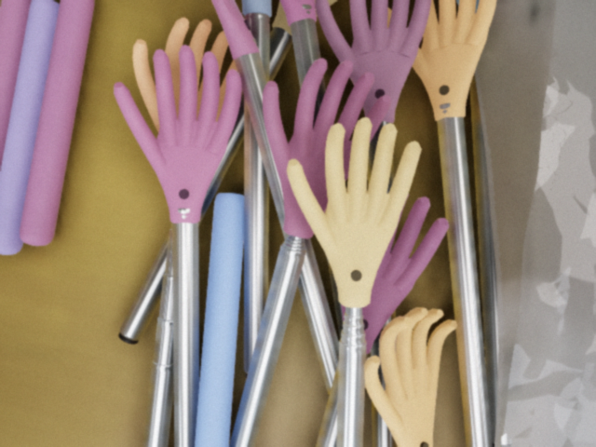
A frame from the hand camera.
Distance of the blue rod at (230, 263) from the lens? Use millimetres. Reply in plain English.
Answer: Relative to the camera, the blue rod at (230, 263) sits at a depth of 193 mm.
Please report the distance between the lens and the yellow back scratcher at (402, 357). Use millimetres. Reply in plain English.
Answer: The yellow back scratcher at (402, 357) has a depth from the camera of 187 mm.
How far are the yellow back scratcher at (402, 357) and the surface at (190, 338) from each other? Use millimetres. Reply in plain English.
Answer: The yellow back scratcher at (402, 357) and the surface at (190, 338) sit about 80 mm from each other.
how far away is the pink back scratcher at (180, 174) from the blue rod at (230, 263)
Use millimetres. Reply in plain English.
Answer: The estimated distance from the pink back scratcher at (180, 174) to the blue rod at (230, 263) is 39 mm.
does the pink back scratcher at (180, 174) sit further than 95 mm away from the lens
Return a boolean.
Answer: True
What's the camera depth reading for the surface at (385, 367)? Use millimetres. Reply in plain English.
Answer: The distance between the camera and the surface at (385, 367) comes out to 183 mm.
